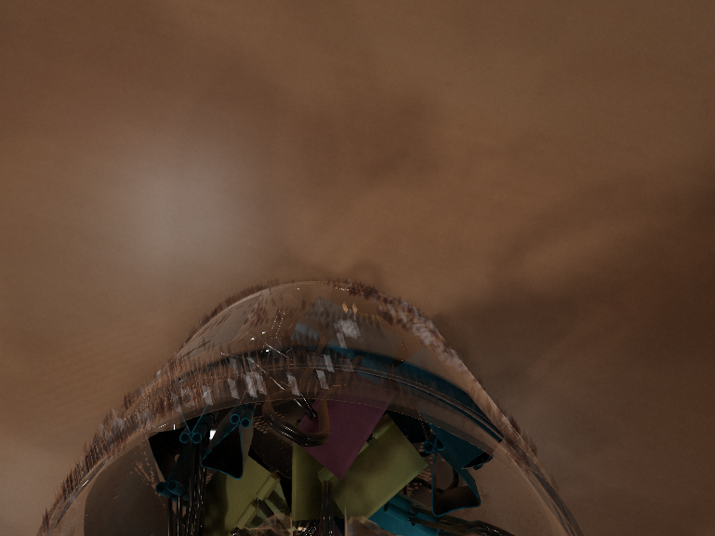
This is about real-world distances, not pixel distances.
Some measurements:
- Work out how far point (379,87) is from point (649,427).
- 0.135 meters
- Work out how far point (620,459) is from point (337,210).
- 0.121 meters
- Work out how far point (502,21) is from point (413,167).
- 0.045 meters
